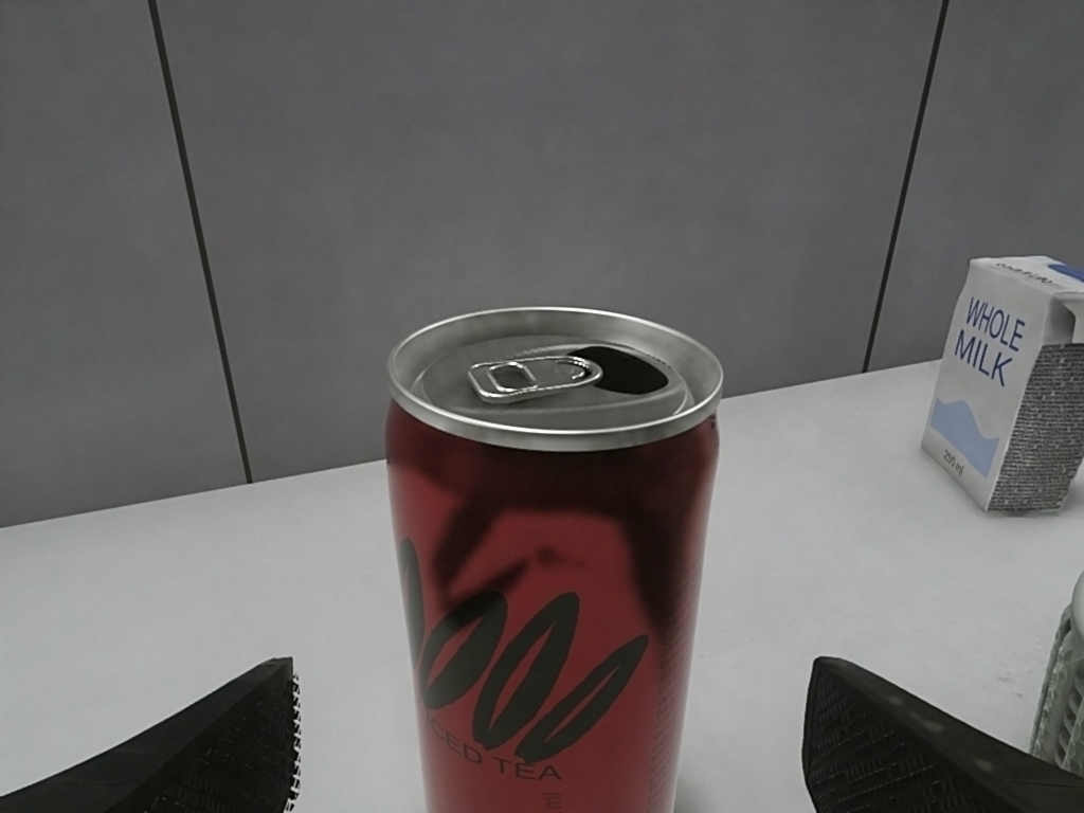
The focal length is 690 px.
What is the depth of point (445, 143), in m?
0.323
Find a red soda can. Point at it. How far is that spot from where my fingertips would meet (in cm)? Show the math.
Where the fingertips would meet: at (555, 706), depth ≈ 11.7 cm
Red soda can: at (598, 535), depth ≈ 9.5 cm
Ahead = object depth - fingertip depth = 9.5 - 11.7 = -2.2 cm
Right of the fingertips ≈ 0.6 cm
Down from the fingertips ≈ -3.3 cm
Distance = sqrt(ahead^2 + right^2 + down^2) = sqrt((-2.2)^2 + 0.6^2 + (-3.3)^2) = 4.0 cm
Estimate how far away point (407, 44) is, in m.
0.301
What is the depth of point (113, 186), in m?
0.283
